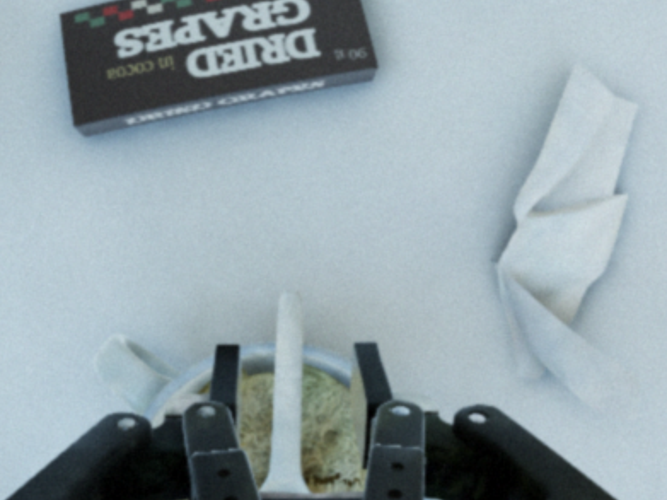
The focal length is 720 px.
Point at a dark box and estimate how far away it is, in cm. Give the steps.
Pixel: (294, 41)
Edges: (66, 74), (364, 16)
Apparent span = √((364 − 66)² + (74 − 16)²) = 304 px
Physical span ≈ 15.4 cm
Depth = focal length × physical span ÷ apparent span = 720 × 15.4 ÷ 304 = 36.5 cm
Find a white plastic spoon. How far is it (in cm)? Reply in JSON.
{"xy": [289, 316], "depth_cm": 25.3}
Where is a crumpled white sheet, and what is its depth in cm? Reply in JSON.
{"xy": [543, 296], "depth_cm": 35.3}
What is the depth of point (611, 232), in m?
0.348
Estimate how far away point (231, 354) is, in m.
0.206
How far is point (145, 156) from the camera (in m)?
0.362
